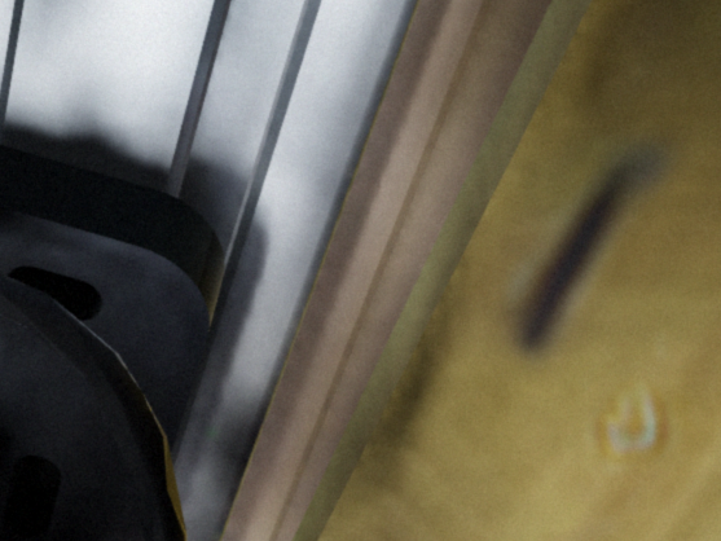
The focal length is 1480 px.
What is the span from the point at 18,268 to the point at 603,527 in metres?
0.085

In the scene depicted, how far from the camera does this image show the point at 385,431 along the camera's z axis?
0.191 m

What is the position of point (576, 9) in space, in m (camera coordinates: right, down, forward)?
(0.022, -0.027, 0.154)

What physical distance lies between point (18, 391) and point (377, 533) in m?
0.058

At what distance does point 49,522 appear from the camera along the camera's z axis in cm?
18.9

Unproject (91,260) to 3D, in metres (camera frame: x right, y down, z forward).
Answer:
(-0.029, -0.001, 0.157)

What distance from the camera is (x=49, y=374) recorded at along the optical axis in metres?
0.169

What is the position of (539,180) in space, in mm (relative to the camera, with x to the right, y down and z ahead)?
(19, -10, 163)

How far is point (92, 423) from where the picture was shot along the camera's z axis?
173 millimetres

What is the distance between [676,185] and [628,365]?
27 millimetres

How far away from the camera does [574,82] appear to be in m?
0.155

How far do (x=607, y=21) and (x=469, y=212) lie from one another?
0.033 metres

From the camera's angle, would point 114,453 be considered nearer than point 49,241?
No

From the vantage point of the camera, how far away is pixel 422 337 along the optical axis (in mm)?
180

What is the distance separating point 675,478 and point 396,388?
0.122 feet

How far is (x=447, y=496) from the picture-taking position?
0.197 metres

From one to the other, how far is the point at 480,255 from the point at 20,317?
0.189ft

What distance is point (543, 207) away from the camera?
165 mm

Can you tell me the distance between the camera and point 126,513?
18.3 centimetres
